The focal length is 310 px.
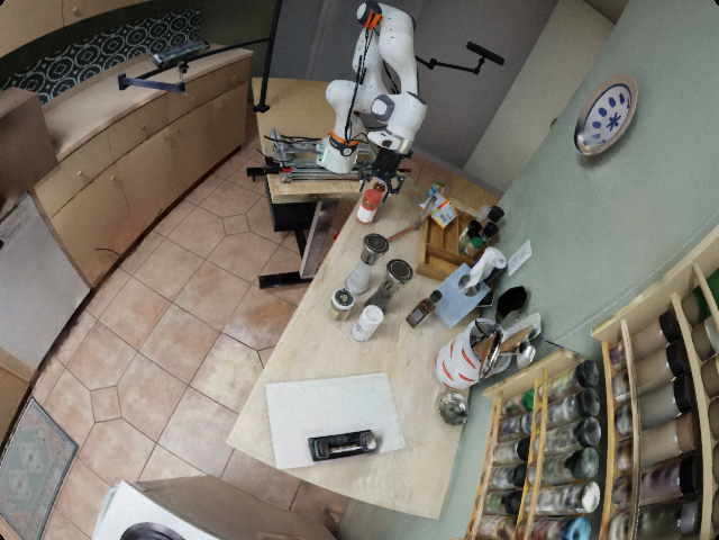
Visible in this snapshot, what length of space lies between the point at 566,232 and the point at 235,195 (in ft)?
7.21

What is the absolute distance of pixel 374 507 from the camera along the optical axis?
92.1 centimetres

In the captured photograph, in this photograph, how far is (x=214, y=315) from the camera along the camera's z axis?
161.8cm

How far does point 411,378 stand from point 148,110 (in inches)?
69.51

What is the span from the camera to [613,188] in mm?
499

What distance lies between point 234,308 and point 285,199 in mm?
836

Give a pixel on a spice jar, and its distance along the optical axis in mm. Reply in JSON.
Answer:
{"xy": [660, 440], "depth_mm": 178}

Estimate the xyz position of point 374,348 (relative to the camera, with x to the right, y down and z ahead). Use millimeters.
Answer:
(39, 203, 781)

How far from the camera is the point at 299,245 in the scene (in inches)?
76.23

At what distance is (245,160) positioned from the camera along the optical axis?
2.47 m

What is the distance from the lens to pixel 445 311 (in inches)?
33.96

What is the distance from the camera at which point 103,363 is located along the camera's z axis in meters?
1.22

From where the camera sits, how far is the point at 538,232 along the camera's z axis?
31.44 inches

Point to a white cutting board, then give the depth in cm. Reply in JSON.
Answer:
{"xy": [300, 416], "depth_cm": 62.0}

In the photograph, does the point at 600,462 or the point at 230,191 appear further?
the point at 230,191

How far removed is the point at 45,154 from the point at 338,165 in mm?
1306

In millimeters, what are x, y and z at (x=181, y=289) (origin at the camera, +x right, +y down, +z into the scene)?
(-1075, 119, 1638)

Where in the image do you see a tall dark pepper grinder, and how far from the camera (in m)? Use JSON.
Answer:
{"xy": [392, 279], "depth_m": 0.692}

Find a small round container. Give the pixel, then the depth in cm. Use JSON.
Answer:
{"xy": [456, 407], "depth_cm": 73.0}

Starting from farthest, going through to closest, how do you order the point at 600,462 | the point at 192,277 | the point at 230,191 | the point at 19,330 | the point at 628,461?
the point at 230,191 > the point at 192,277 > the point at 19,330 > the point at 600,462 > the point at 628,461

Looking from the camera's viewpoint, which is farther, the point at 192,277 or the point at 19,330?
the point at 192,277
